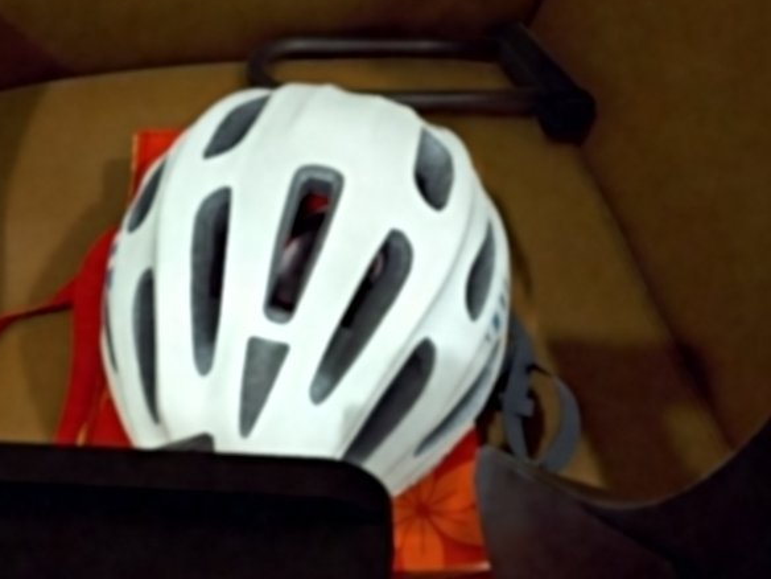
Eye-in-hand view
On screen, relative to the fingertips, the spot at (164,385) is higher.
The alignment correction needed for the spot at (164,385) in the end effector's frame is 0.076 m to the left and 0.055 m down.
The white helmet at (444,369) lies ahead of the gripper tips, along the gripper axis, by 0.098 m.
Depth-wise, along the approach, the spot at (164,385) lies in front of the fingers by 0.078 m.
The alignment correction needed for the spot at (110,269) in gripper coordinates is 0.118 m to the left and 0.042 m down.
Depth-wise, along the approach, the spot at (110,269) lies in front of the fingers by 0.140 m.
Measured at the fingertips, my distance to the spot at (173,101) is 0.414 m.
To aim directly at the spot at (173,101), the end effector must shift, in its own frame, down.
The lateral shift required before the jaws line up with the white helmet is 0.039 m to the right.
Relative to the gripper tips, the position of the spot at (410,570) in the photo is lower.
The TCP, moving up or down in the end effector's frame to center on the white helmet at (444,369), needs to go 0.062 m down.
